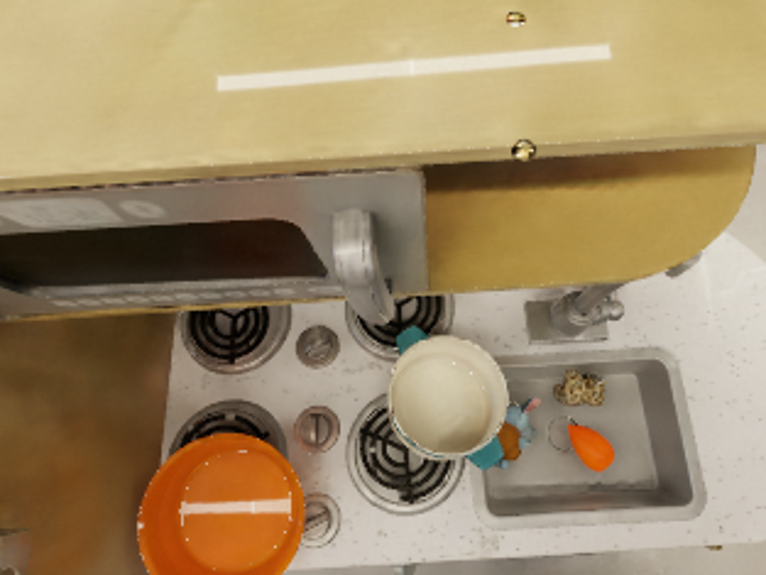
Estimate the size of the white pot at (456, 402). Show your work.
Actual span ≈ 13.0 cm
Edges: (438, 459), (461, 337)
Apparent span = √((461 - 438)² + (459 - 337)²) = 124 px
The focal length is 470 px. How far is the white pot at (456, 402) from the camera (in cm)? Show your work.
Distance from the camera = focal length · actual span / apparent span = 470 · 13.0 / 124 = 49.3 cm
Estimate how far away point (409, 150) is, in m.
0.17
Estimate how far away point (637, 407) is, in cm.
60.7
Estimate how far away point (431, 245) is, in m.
0.35
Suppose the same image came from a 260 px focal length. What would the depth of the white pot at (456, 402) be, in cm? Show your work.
Distance from the camera = focal length · actual span / apparent span = 260 · 13.0 / 124 = 27.3 cm
